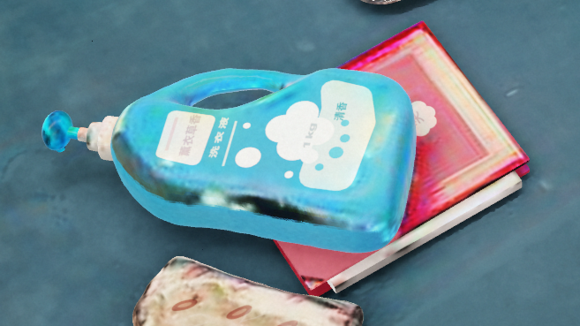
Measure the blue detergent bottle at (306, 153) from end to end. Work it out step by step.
Physical span ≈ 22.7 cm
Edge pixels: (114, 124), (413, 170)
Apparent span = √((413 - 114)² + (170 - 124)²) = 303 px
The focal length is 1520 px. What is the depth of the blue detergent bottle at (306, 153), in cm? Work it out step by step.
Depth = focal length × physical span / apparent span = 1520 × 22.7 / 303 = 113.9 cm
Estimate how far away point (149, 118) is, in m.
1.138
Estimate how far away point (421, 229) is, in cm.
114.1
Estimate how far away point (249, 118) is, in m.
1.128
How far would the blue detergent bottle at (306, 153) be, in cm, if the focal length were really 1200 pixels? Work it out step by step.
Depth = focal length × physical span / apparent span = 1200 × 22.7 / 303 = 89.9 cm
